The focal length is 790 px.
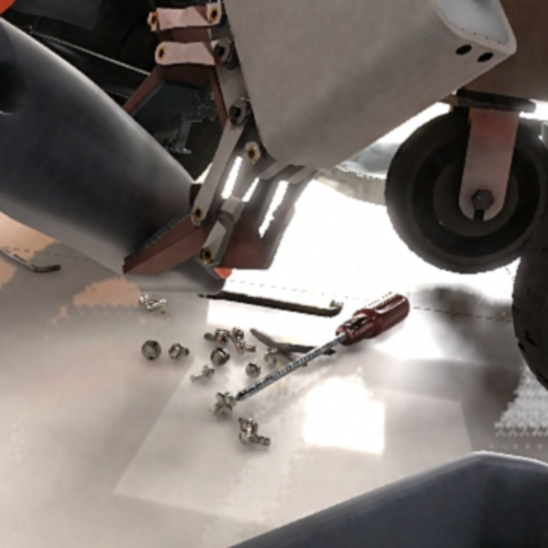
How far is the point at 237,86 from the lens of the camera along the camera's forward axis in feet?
1.007

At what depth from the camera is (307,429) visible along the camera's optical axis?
472 mm

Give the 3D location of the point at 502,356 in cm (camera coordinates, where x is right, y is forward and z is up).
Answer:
(17.7, 63.8, -6.3)

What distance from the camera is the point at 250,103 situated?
29.6cm

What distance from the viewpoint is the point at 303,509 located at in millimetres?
389

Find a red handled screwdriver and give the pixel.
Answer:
[369, 321]

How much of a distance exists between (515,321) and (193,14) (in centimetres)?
27.2

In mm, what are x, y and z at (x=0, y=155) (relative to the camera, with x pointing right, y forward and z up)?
(-91, 254, 39)

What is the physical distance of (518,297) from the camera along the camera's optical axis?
47.0 cm

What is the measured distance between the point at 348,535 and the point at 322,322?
1.202 feet

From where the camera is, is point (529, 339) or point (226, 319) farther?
point (226, 319)

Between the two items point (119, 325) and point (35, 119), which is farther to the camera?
point (119, 325)

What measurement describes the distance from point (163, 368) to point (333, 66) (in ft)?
1.051

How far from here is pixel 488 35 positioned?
0.244 m

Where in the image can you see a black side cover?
[68, 151]

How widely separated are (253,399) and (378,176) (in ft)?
2.642

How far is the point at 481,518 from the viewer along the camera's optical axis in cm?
36.1

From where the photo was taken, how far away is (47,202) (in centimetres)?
28.4
